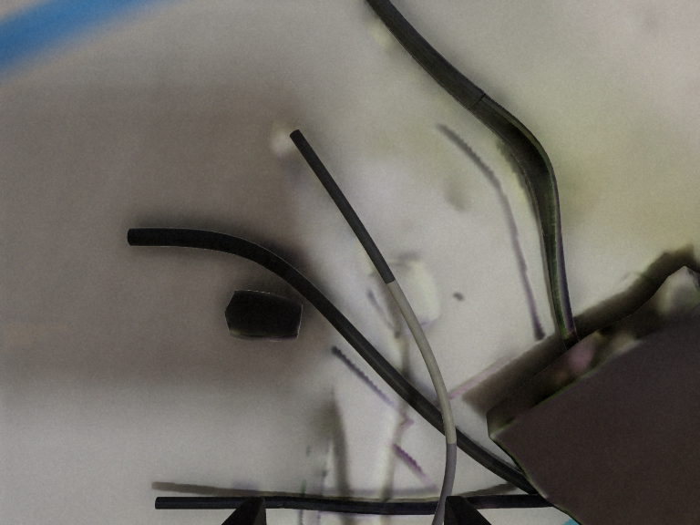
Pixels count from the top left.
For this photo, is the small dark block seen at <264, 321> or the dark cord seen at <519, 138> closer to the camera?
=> The dark cord.
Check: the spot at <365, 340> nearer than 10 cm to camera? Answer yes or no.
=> No.
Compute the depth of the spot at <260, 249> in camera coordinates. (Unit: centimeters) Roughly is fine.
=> 15 cm.
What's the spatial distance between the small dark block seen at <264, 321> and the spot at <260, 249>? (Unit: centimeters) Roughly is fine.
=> 2 cm.
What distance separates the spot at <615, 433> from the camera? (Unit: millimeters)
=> 153 mm.
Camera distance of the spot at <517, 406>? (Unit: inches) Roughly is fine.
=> 6 in.
